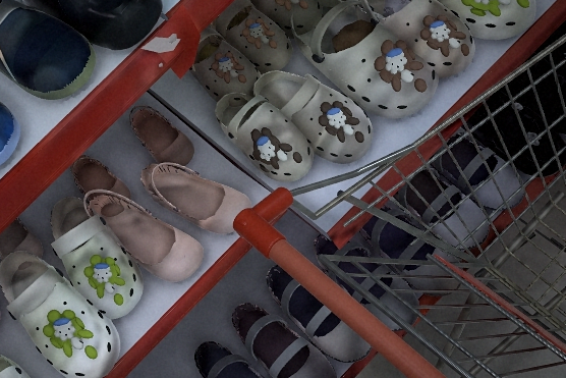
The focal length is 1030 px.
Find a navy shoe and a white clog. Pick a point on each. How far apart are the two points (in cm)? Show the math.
Navy shoe: pixel (13, 29), depth ≈ 96.6 cm
White clog: pixel (392, 2), depth ≈ 127.7 cm
Difference across the image ≈ 40.8 cm
Depth difference = 127.7 - 96.6 = 31.1 cm
Total distance = sqrt(difference across the image^2 + depth difference^2) = sqrt(40.8^2 + 31.1^2) = 51.3 cm
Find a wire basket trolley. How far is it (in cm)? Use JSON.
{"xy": [282, 251], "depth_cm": 99.8}
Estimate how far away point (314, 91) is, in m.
1.272
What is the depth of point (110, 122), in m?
0.990
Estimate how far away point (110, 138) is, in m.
1.388
